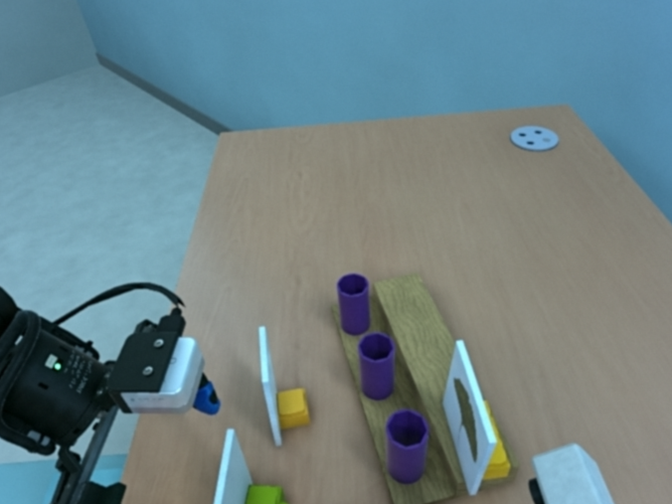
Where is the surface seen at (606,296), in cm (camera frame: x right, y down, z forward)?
(33.9, 5.6, 62.3)

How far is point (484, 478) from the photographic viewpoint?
1.439ft

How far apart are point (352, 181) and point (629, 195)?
0.437 metres

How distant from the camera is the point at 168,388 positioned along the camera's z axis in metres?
0.292

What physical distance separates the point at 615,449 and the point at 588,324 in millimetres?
156

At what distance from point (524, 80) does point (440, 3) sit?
282 millimetres

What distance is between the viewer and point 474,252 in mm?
699

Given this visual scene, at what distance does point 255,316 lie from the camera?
0.640 meters

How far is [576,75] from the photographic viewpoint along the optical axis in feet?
3.439

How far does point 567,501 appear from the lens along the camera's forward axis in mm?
275

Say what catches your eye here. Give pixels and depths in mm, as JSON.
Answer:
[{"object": "wooden stand", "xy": [402, 398], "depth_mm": 530}, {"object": "machine", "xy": [585, 494], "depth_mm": 271}, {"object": "white leaf card", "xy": [254, 502], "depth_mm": 447}]

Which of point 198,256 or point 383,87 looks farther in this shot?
point 383,87

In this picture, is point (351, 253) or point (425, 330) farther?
point (351, 253)

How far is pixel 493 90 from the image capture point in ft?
3.993

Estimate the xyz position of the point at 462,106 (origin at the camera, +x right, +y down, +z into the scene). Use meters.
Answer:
(0.336, -0.386, 1.311)

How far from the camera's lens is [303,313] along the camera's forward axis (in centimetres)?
63.8

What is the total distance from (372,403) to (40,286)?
1688 millimetres

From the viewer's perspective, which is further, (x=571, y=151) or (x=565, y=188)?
(x=571, y=151)
